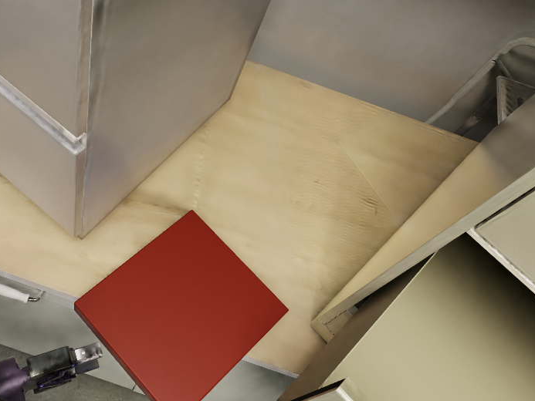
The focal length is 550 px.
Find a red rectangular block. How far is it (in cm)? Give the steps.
Position in the image: (195, 301)
Endpoints: (120, 365), (243, 262)
Span in pixels = √((243 − 120)² + (365 − 262)²) = 160 px
True span ≈ 27.0 cm
Distance = focal length × true span ÷ span in pixels = 550 × 27.0 ÷ 160 = 92.8 cm
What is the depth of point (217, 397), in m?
1.35
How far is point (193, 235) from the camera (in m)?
0.97
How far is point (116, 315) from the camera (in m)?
0.88
